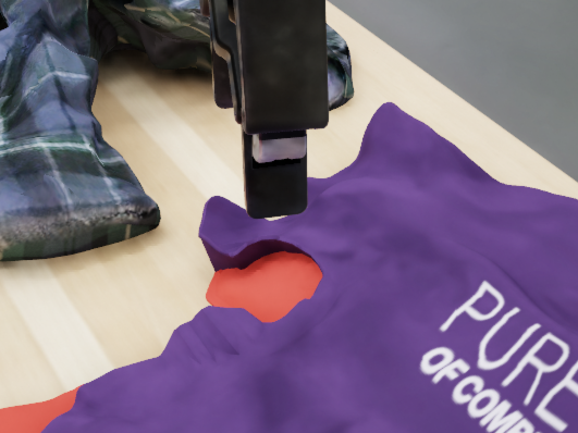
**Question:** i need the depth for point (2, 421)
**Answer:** The depth is 23.0 inches.

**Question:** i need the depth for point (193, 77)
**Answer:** The depth is 34.6 inches.

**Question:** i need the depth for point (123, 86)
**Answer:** The depth is 34.1 inches.

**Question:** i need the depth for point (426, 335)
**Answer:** The depth is 22.6 inches.

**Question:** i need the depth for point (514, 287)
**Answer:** The depth is 23.3 inches.

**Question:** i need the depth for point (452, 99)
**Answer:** The depth is 34.0 inches.

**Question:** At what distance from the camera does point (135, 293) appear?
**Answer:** 26.5 inches or so.

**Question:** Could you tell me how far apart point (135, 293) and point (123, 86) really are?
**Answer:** I get 9.1 inches.

